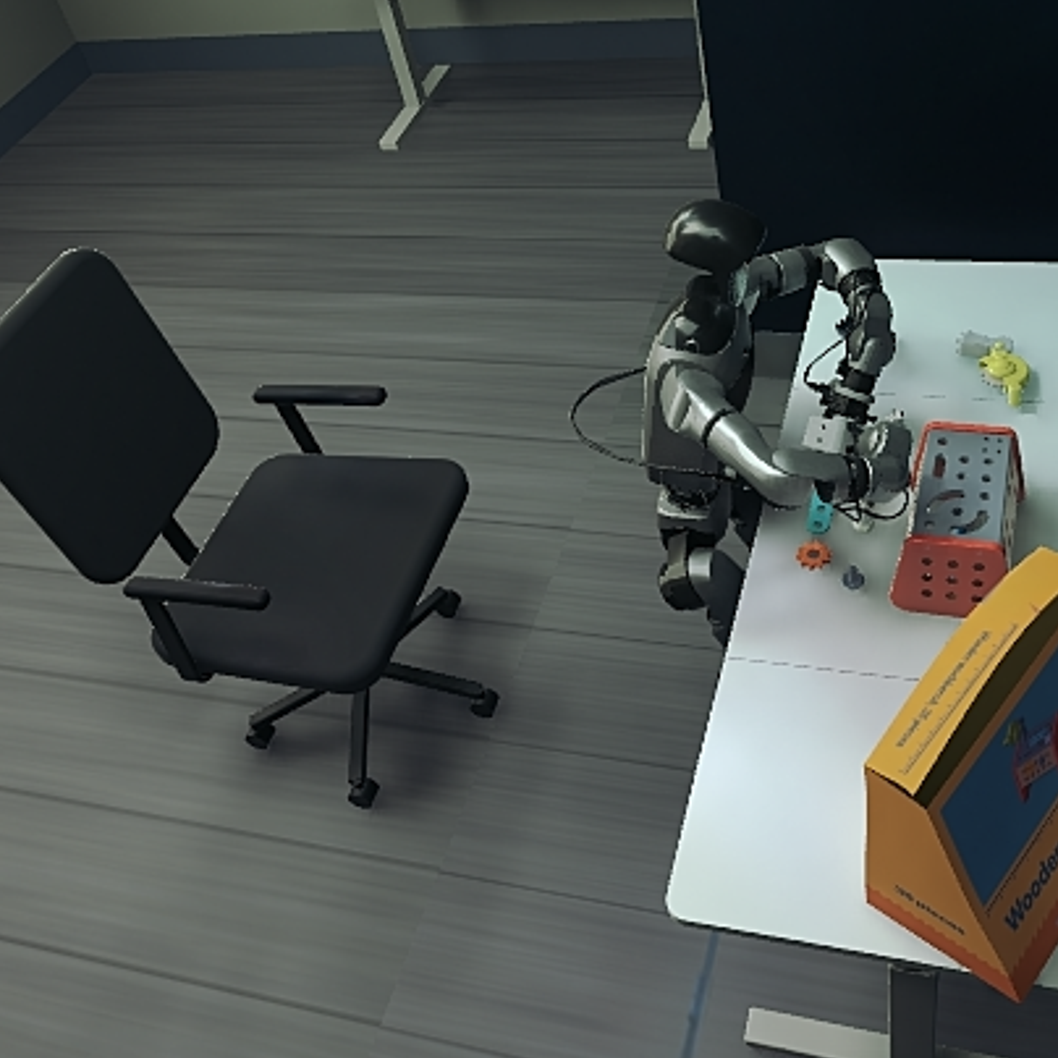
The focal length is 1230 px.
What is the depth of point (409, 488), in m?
2.531
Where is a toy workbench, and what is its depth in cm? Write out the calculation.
Location: (946, 590)
Endpoints: (945, 615), (979, 424)
Apparent size = sqrt((979 - 945)**2 + (615 - 424)**2) = 194 px
Actual size ~ 29.2 cm
Distance from the camera = focal length * actual size / apparent size = 1230 * 29.2 / 194 = 185.1 cm
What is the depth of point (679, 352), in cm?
175.1
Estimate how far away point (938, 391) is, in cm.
215.0
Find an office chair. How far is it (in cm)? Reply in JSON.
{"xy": [328, 556], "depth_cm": 242.9}
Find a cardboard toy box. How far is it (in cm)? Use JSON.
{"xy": [1027, 847], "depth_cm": 140.0}
